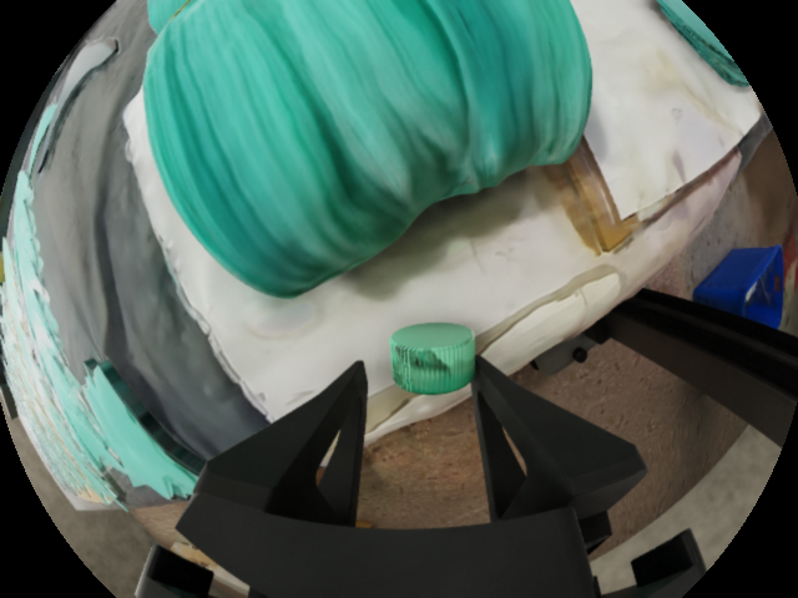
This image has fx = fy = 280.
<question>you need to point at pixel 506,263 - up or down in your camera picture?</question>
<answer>up</answer>
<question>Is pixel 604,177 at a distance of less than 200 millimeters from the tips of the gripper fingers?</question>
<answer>yep</answer>
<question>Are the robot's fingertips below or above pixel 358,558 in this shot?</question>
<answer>above</answer>
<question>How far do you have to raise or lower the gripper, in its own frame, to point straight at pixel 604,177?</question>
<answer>up by 82 millimeters</answer>
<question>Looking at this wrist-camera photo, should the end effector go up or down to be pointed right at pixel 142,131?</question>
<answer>up</answer>
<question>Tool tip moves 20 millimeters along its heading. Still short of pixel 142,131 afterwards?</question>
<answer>yep</answer>
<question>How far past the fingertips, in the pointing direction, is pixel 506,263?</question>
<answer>22 millimeters</answer>
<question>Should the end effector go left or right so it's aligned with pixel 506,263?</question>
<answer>right</answer>
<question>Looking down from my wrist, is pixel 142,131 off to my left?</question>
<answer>yep</answer>
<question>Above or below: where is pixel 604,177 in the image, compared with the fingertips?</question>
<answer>above</answer>
